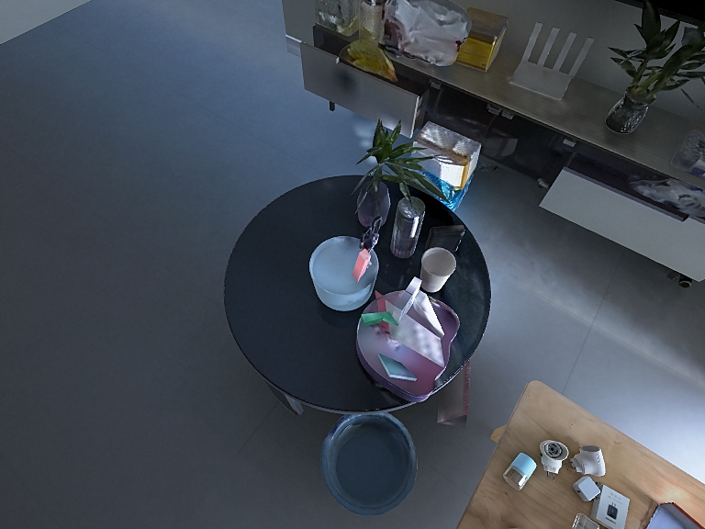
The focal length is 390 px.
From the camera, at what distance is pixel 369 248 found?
0.957m

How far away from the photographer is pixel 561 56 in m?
1.474

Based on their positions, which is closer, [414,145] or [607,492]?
[607,492]

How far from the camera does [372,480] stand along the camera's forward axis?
47.98 inches

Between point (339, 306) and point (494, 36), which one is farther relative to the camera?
point (494, 36)

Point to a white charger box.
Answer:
(606,501)

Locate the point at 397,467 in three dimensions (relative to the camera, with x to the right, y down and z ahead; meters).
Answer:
(0.134, 0.611, 1.192)

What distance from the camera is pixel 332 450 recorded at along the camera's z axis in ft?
3.650

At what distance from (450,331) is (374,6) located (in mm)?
1277

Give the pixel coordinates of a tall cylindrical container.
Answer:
[411,218]

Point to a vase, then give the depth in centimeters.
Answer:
(640, 95), 131.4 centimeters

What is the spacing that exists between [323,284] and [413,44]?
3.617 ft

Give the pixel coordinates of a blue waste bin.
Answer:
(371, 478)

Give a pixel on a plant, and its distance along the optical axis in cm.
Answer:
[374, 189], 105.7 cm

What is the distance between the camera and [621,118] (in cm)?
134.1

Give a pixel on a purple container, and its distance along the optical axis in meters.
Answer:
(397,323), 0.943 meters

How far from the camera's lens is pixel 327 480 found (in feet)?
3.228

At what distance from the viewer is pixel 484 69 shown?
1544 millimetres

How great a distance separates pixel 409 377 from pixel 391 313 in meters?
0.156

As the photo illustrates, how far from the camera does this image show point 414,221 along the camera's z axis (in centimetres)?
97.0

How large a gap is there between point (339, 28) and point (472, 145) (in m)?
0.748

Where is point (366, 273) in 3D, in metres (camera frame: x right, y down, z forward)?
(0.036, 0.022, 0.990)

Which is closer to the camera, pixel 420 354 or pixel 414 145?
pixel 420 354
